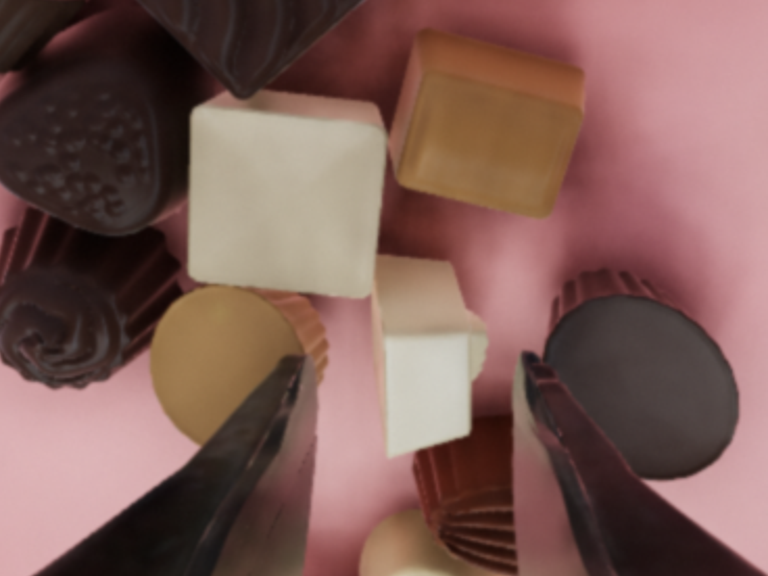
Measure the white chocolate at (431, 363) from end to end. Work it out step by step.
Physical span ≈ 2.9 cm
Edge pixels: (426, 258), (435, 444)
Span in pixels = sqrt((435 - 426)^2 + (444 - 258)^2) = 186 px
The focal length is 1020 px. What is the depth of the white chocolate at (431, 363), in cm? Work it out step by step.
Depth = focal length * physical span / span in pixels = 1020 * 2.9 / 186 = 15.9 cm
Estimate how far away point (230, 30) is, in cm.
13.1
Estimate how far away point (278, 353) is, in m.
0.147
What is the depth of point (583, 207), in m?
0.159
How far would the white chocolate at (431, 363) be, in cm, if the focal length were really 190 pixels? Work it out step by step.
Depth = focal length * physical span / span in pixels = 190 * 2.9 / 186 = 3.0 cm
